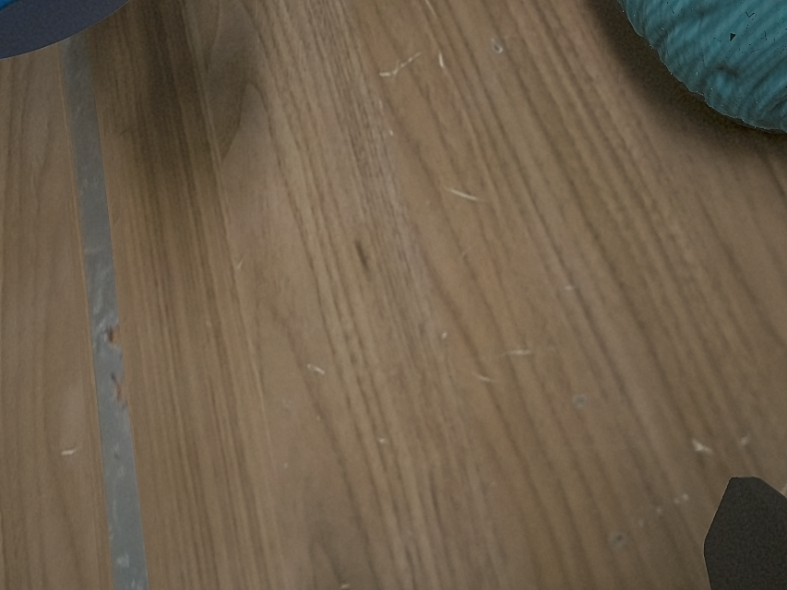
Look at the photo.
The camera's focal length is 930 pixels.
* **end effector tip to the surface at [107, 46] distance:** 44.6 centimetres.
* **required lateral move for the surface at [673, 205]:** Right.
* **TCP lateral offset to the surface at [81, 529]:** Left by 10.4 centimetres.
* **approach-axis distance from fingertips to the surface at [81, 529]:** 18.2 centimetres.
